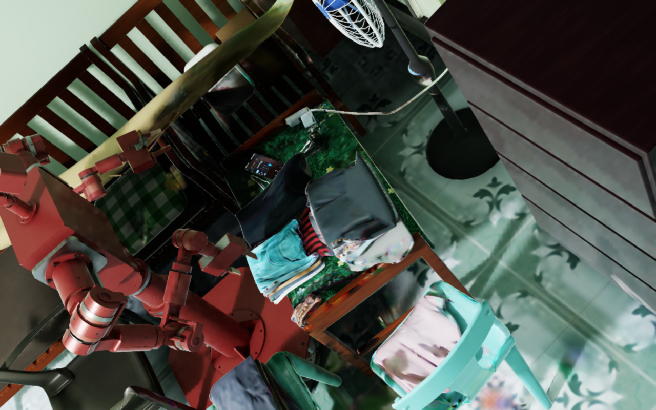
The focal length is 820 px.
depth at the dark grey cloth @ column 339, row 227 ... 2.59 meters
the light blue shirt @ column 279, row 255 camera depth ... 2.75 meters
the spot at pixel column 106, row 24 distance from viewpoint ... 3.81 meters
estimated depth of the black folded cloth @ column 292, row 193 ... 2.86 meters
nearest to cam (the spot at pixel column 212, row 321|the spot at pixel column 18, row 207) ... the spot at pixel column 18, row 207
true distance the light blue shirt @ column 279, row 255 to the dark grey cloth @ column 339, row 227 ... 0.28 meters
